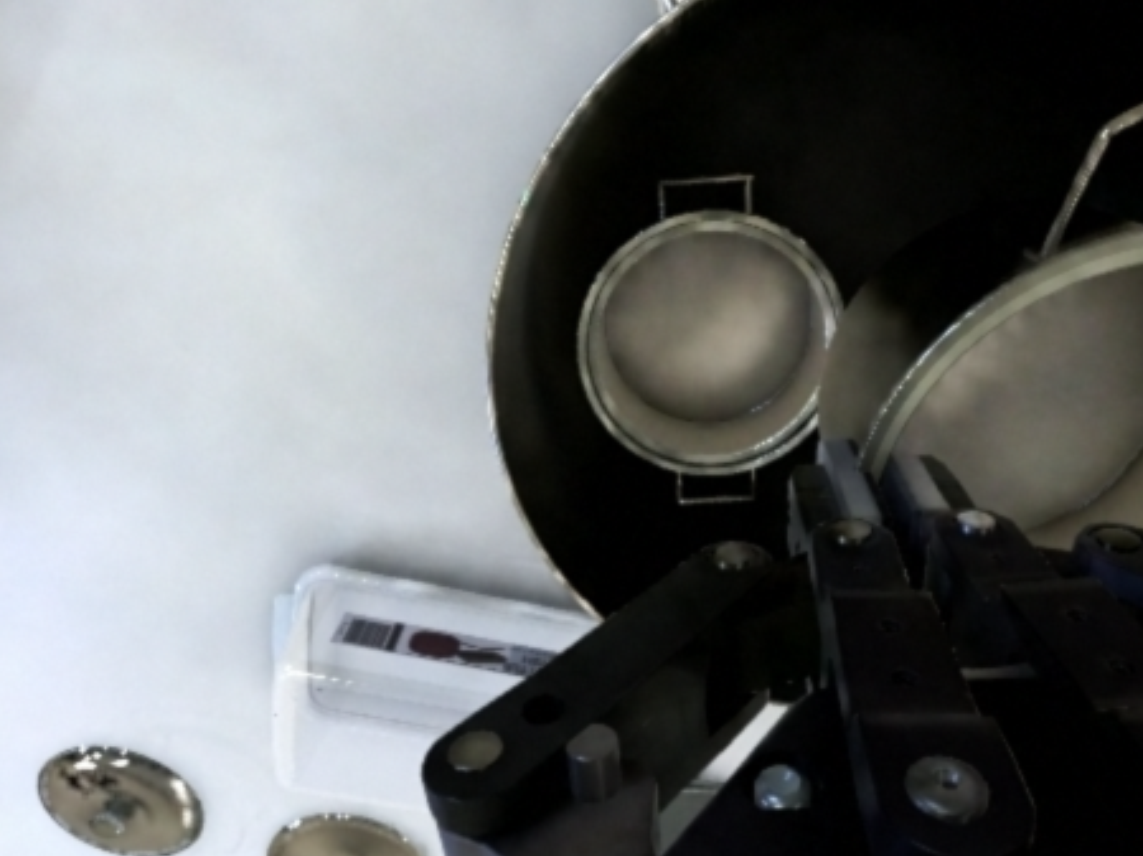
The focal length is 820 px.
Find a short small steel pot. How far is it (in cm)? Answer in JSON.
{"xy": [725, 389], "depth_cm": 35.0}
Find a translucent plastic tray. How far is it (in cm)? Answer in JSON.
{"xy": [283, 610], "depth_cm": 39.1}
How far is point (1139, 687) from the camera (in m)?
0.082
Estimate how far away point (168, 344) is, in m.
0.345
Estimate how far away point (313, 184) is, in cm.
31.4
